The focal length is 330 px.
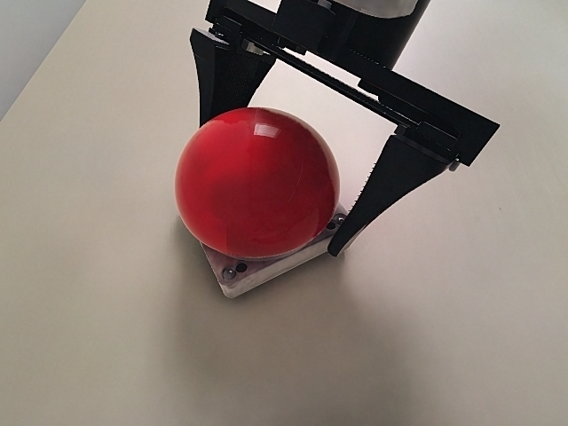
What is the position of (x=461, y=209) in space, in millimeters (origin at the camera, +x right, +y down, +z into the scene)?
(122, -3, 225)

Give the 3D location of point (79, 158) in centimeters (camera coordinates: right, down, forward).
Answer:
(-15.4, -4.1, 24.8)

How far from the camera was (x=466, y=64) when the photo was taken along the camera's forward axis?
0.31 meters

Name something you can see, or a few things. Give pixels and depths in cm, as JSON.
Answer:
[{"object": "red button", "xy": [255, 172], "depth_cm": 14.6}]

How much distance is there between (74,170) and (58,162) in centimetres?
1.6

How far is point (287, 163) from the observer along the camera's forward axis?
5.92 inches

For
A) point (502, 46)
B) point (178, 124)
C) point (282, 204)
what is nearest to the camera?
point (282, 204)

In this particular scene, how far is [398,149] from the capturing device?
0.13 m

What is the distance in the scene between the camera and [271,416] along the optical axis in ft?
0.53

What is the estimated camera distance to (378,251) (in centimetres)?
20.8

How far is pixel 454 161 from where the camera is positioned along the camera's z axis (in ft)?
0.46

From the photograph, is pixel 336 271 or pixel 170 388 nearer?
pixel 170 388

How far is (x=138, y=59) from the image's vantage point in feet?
1.03

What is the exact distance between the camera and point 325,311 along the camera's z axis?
188 mm

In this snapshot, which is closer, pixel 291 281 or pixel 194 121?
pixel 291 281

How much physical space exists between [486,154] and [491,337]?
0.14 metres

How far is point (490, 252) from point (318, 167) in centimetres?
13.3

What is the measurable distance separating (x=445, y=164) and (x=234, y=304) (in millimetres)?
131
